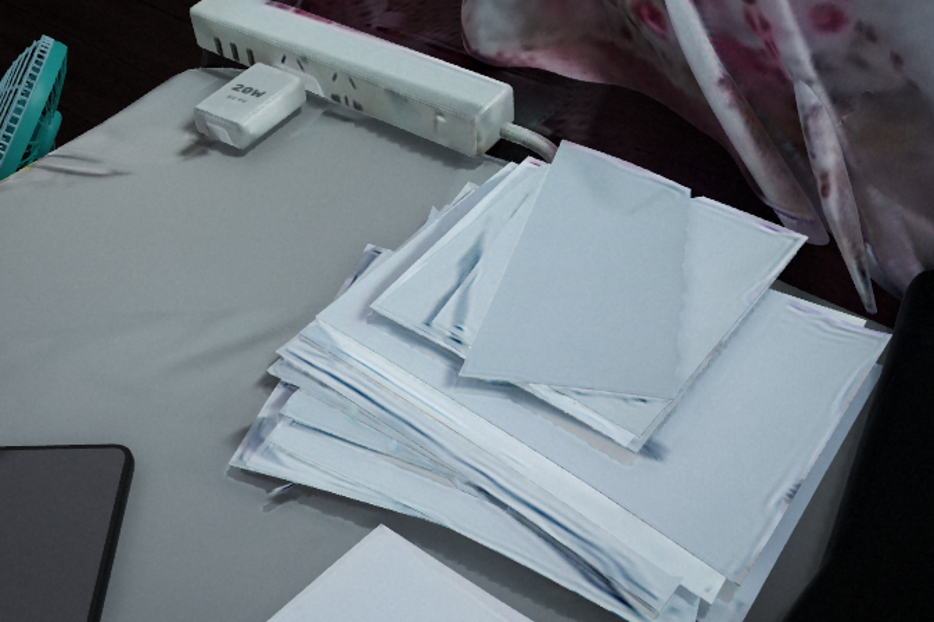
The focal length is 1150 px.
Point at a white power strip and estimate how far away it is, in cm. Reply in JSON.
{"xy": [397, 86], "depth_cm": 63.6}
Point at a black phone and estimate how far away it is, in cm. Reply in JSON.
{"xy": [56, 506], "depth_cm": 47.5}
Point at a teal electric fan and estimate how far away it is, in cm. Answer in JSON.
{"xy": [42, 135], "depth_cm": 80.6}
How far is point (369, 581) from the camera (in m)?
0.448
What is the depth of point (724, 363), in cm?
48.7
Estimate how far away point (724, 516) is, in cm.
44.1
